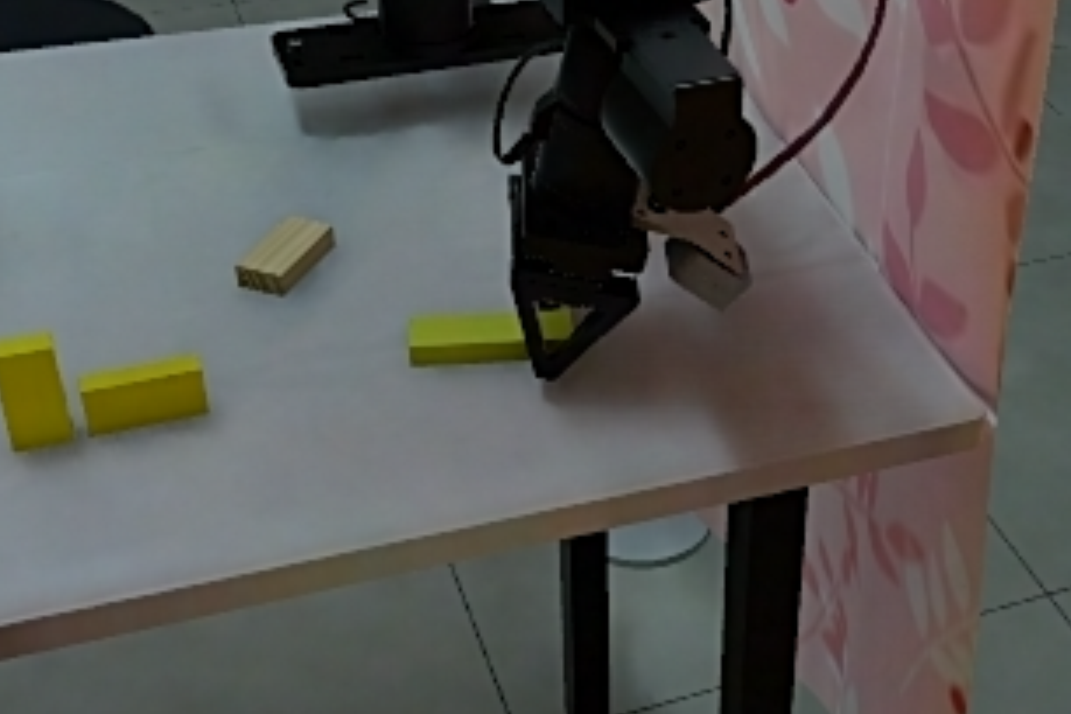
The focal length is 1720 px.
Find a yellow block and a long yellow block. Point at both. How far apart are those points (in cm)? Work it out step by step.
Yellow block: pixel (103, 390), depth ≈ 87.0 cm
Long yellow block: pixel (470, 344), depth ≈ 94.3 cm
Offset across the image ≈ 17.3 cm
Depth offset = 94.3 - 87.0 = 7.3 cm
Distance = √(offset across the image² + depth offset²) = √(17.3² + 7.3²) = 18.8 cm
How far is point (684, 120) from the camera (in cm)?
78.9
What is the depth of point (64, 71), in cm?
120.7
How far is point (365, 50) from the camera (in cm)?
114.9
